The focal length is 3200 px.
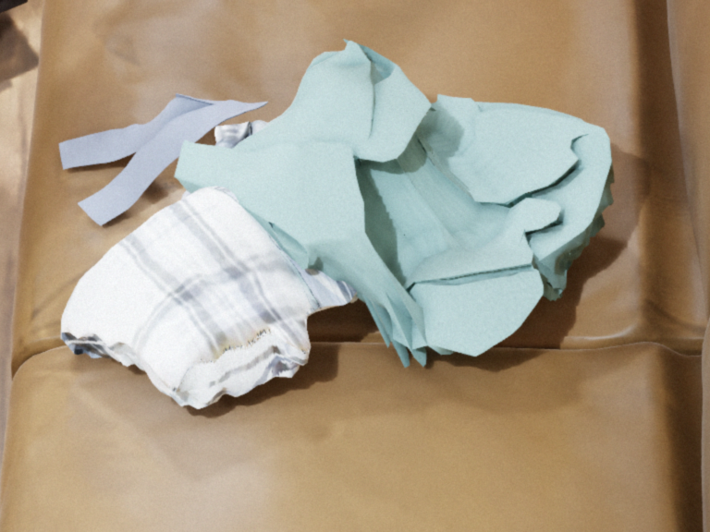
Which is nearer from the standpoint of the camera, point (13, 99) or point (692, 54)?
point (692, 54)

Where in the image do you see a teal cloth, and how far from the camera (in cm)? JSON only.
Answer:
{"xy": [429, 213], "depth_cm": 240.0}

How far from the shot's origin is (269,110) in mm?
2551

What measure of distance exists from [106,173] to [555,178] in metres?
0.364

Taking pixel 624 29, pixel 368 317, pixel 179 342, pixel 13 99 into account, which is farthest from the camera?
pixel 13 99

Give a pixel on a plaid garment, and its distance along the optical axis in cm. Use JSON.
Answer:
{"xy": [208, 334], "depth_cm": 228.7}

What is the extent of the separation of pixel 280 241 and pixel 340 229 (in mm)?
45

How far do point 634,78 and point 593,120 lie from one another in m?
0.055

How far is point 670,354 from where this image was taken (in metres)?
2.412

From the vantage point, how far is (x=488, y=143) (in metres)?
2.430

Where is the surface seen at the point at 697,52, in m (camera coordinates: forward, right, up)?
(2.464, 0.263, 0.164)

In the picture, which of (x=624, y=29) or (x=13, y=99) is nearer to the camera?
(x=624, y=29)

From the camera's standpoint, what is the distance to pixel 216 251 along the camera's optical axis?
2.314m

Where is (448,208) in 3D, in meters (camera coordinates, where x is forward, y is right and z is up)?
(2.407, 0.070, 0.043)

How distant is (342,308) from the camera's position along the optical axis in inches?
95.94

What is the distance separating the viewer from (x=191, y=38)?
102.44 inches

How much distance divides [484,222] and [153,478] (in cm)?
32.9

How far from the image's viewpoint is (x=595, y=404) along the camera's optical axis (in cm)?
237.2

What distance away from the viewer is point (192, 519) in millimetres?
2259
